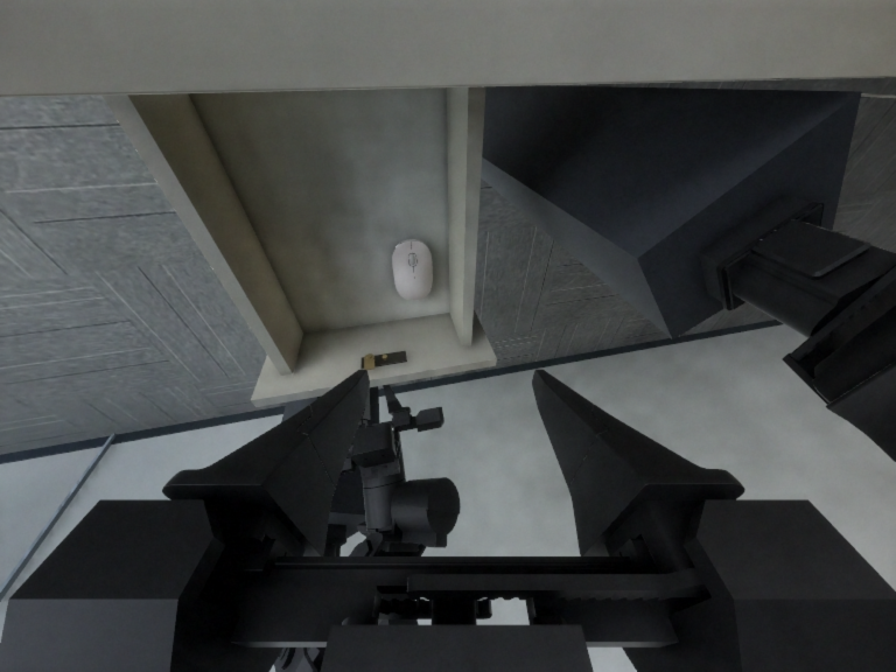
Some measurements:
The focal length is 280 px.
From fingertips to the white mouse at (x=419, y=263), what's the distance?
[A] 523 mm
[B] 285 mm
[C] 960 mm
B
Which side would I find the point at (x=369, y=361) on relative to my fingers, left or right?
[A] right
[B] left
B
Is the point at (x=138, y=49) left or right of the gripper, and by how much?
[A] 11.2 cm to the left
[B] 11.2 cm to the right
A
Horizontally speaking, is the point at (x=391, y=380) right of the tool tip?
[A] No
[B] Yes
A
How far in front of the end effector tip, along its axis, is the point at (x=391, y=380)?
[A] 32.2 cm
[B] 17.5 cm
B
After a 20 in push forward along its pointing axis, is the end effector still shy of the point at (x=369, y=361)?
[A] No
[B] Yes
A
